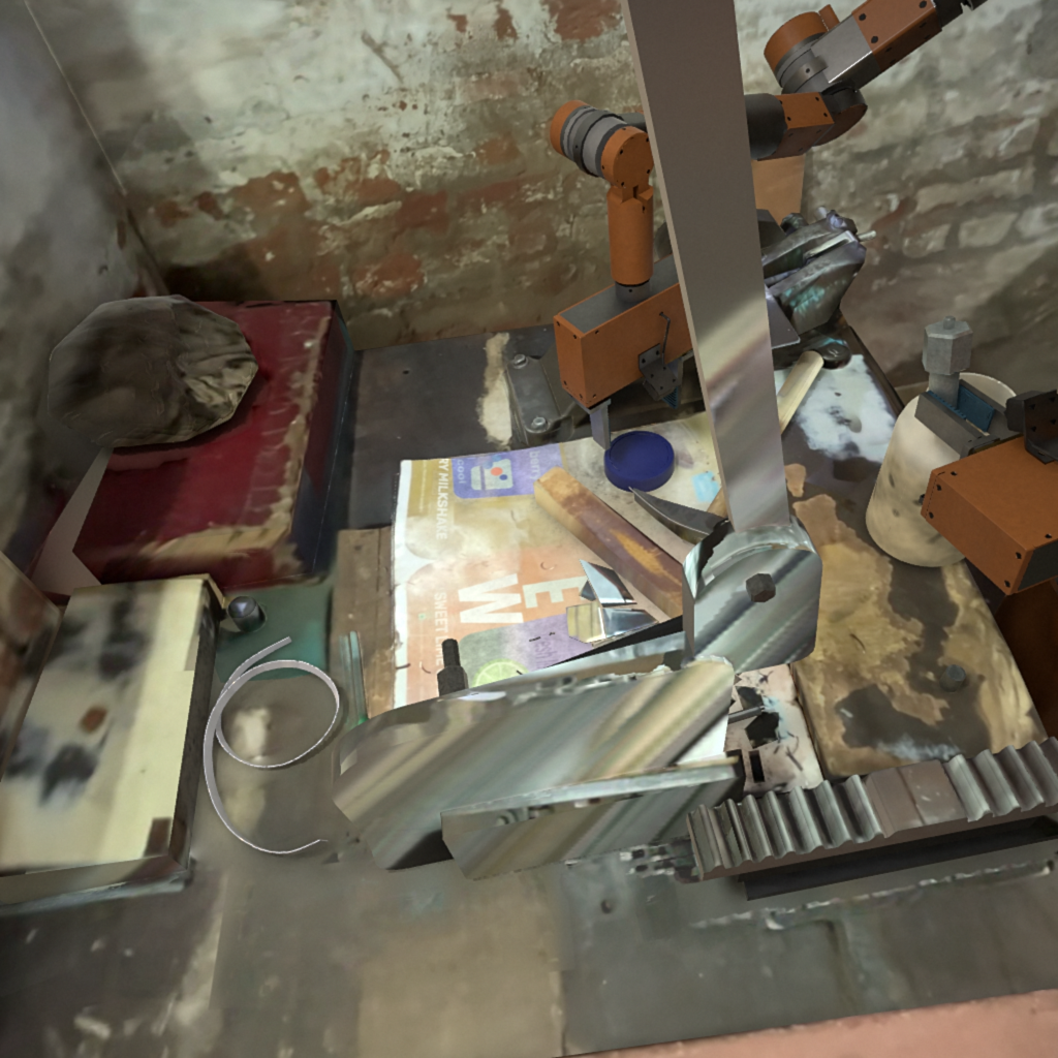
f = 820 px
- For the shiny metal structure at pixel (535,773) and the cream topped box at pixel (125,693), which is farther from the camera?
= cream topped box
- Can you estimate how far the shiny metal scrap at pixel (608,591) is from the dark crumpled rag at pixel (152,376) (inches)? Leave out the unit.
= 21.6
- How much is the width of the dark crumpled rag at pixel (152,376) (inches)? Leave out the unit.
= 9.8
